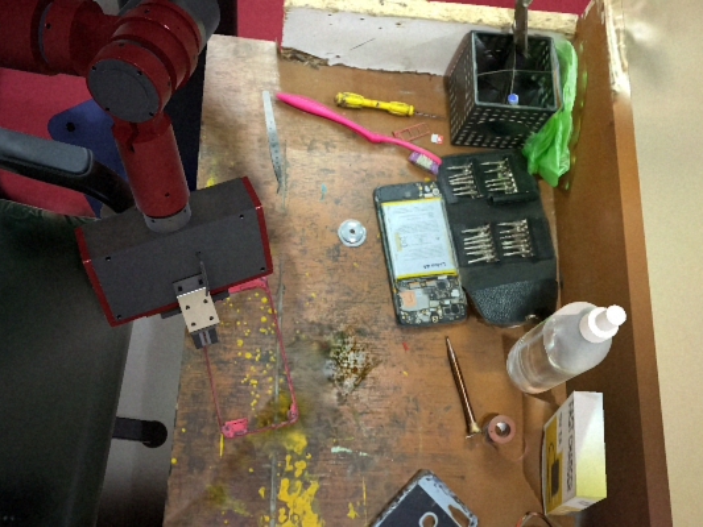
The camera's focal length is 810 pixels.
So how far away from us is the clear spray bottle at pixel (x=534, y=355) in this picture? Around 737 mm.
Depth comparison between point (x=507, y=293) and the charger box at pixel (x=584, y=415): which is farther? Point (x=507, y=293) is the farther one.
distance from camera to the black mesh pen holder at pixel (x=483, y=75)? That's 826 mm.
Depth reading at the opened black phone at pixel (x=402, y=240)? Looks like 843 mm.
Which lies at the greater depth: the green plastic bag at pixel (x=548, y=161) or point (x=136, y=295)? The green plastic bag at pixel (x=548, y=161) is the farther one.
The black screwdriver bit wallet at pixel (x=507, y=199) is how far from the camera? Around 870 mm.
Point (x=486, y=320) — depth? Roughly 802 mm.
